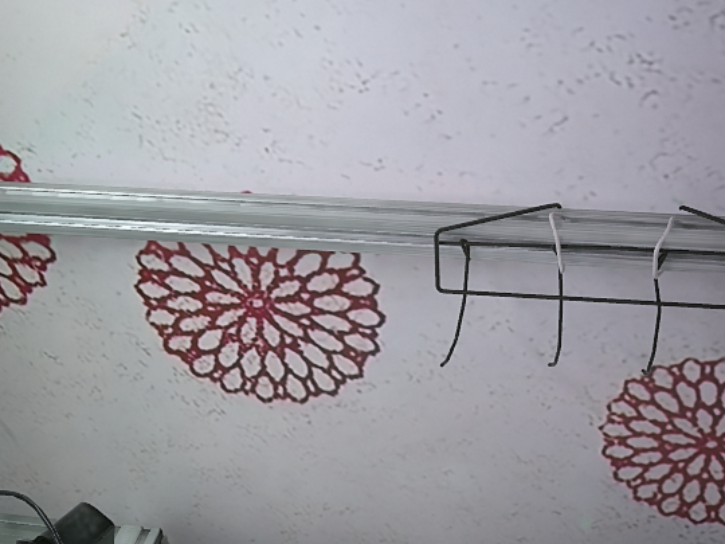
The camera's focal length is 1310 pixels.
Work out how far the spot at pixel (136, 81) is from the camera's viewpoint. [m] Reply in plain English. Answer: The depth of the spot at pixel (136, 81) is 0.964m.
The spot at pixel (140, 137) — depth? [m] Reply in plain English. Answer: The camera sees the spot at pixel (140, 137) at a depth of 0.992m.
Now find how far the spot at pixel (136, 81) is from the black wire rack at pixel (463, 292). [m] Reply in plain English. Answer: The direct distance between the black wire rack at pixel (463, 292) and the spot at pixel (136, 81) works out to 0.285m.
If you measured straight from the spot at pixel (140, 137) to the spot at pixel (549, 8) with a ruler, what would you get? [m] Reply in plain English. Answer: From the spot at pixel (140, 137) to the spot at pixel (549, 8) it is 0.329m.
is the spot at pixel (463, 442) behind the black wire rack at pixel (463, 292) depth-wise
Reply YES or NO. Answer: YES
